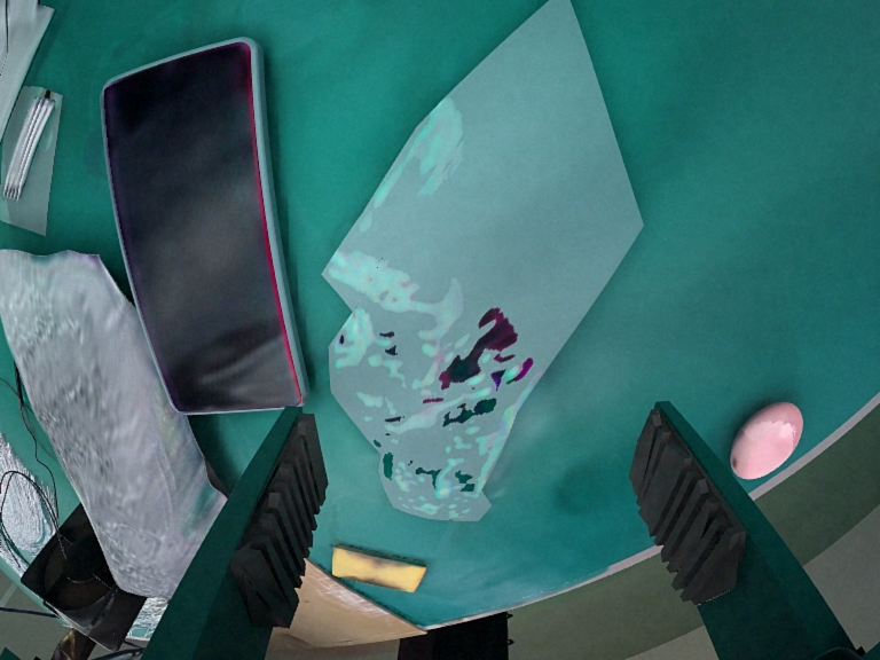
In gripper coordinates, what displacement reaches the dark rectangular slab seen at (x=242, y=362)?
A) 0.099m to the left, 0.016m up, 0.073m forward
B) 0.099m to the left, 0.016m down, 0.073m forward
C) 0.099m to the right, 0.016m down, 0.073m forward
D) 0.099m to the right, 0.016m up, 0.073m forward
B) 0.099m to the left, 0.016m down, 0.073m forward
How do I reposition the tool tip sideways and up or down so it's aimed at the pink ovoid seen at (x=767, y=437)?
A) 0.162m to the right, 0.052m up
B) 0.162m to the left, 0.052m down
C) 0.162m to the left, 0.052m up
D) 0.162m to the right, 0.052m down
D) 0.162m to the right, 0.052m down
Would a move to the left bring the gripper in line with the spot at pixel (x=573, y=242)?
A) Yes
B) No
B) No
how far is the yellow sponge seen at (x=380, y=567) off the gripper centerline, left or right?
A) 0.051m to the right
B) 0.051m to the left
B) 0.051m to the left
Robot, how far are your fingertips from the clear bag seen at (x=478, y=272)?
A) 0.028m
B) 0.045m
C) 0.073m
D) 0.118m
C) 0.073m
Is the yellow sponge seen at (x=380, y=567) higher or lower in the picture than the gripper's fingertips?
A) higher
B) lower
B) lower
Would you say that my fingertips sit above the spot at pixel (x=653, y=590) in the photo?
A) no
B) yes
B) yes
